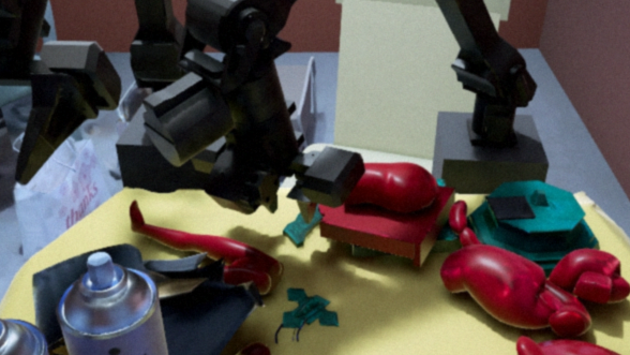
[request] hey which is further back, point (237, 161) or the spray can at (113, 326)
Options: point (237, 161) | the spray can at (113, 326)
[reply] point (237, 161)
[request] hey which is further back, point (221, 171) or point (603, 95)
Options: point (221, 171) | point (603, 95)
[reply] point (603, 95)
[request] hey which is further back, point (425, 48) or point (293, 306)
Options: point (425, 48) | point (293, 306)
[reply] point (425, 48)
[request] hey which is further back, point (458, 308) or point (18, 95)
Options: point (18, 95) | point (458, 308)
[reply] point (18, 95)
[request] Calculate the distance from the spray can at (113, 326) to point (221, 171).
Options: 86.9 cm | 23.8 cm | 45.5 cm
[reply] 23.8 cm
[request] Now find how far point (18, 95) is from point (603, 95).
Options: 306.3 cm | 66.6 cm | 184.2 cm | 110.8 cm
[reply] 184.2 cm
